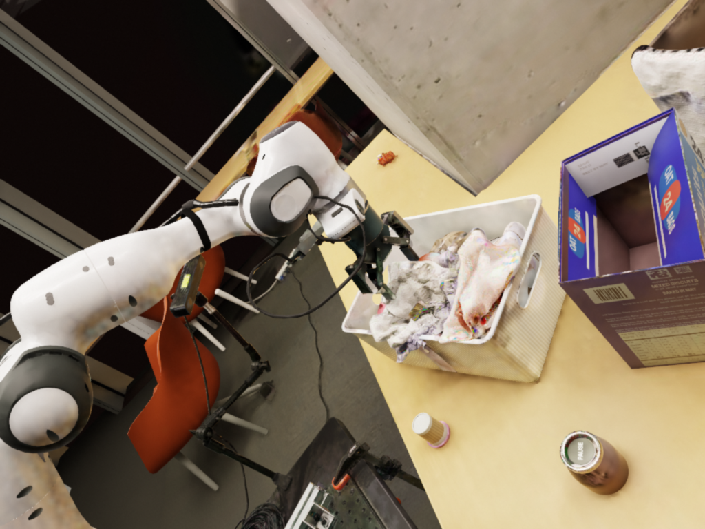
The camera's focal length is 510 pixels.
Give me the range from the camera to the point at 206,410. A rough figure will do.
251 centimeters.
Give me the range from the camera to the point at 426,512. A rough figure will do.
175 centimeters.
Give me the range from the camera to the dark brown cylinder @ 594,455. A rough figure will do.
66 centimeters.
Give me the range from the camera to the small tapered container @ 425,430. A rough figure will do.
90 centimeters.
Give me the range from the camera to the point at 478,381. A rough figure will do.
95 centimeters.
